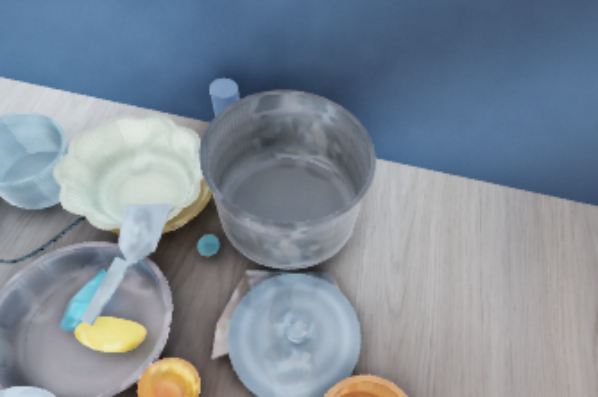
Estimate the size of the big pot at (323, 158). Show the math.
Actual size ≈ 13.2 cm
Edges: (262, 93), (326, 259)
Size in the image = √((326 - 262)² + (259 - 93)²) = 178 px
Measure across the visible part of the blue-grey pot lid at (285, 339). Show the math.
Actual size ≈ 9.4 cm
Edges: (227, 339), (359, 339)
Size in the image = 359 - 227 = 132 px
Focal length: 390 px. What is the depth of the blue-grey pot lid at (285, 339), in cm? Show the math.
Distance = focal length · actual size / size in the image = 390 · 9.4 / 132 = 27.8 cm
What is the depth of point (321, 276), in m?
0.31
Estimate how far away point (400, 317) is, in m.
0.30
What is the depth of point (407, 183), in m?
0.36
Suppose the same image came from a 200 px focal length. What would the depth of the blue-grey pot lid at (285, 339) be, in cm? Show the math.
Distance = focal length · actual size / size in the image = 200 · 9.4 / 132 = 14.2 cm
